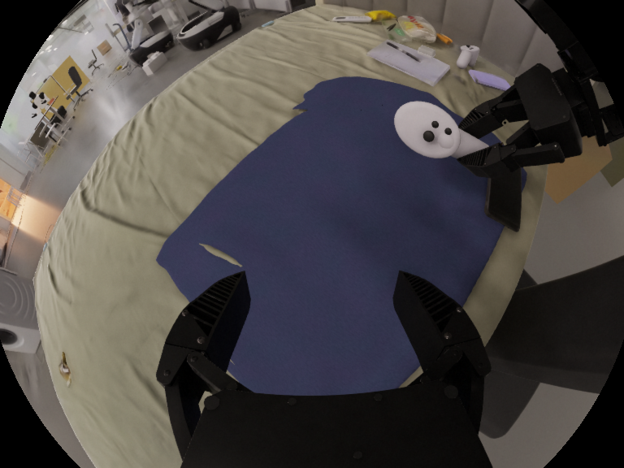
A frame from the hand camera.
- How far is the lilac power bank located at [496, 80] from me, looking through this camera (meters)? Just the number.
= 0.414
- Estimate the distance between the camera and the white game controller located at [423, 125]. Answer in meters. Just the number.
= 0.211
- Which is farther out, point [407, 227] or the white flat box located at [434, 69]?
= white flat box located at [434, 69]
- which one is more distant point [244, 389] or point [401, 245]
= point [401, 245]
- Distance of point [214, 380] from the lens (meters)? Just the number.
= 0.066
- Which is at a greater distance from the camera, point [362, 312] or point [511, 138]?
= point [362, 312]
